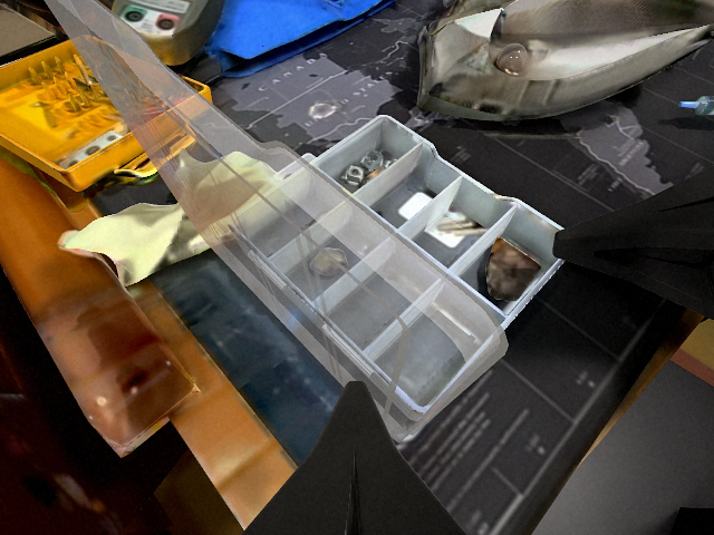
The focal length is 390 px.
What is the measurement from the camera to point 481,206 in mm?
207

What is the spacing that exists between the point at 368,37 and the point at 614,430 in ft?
2.389

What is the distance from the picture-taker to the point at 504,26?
0.773ft

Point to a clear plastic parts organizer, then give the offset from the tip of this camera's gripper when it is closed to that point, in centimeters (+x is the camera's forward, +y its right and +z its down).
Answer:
(414, 347), offset (-4.9, 0.9, -2.4)

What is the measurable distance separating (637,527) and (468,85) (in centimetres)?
72.5

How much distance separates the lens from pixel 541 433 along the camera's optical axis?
16.4 centimetres

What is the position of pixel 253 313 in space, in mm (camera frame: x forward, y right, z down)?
(194, -51, 23)

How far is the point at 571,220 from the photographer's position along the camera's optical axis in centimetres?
21.9

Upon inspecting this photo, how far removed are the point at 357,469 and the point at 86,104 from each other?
0.291 meters

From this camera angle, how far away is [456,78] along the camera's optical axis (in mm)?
242

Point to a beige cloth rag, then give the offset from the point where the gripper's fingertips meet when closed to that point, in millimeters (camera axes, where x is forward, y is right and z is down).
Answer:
[140, 227], offset (84, -105, -55)

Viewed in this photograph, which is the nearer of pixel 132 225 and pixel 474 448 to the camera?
pixel 474 448

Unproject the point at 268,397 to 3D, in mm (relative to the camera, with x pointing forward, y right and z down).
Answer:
(174, -39, 57)

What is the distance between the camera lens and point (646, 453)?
2.151 ft

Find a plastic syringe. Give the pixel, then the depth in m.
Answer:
(703,105), 0.243 m

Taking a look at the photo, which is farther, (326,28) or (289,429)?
(326,28)

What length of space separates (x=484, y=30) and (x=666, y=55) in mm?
100

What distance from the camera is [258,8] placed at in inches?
10.89

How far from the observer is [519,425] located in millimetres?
166

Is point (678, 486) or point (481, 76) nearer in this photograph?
point (481, 76)
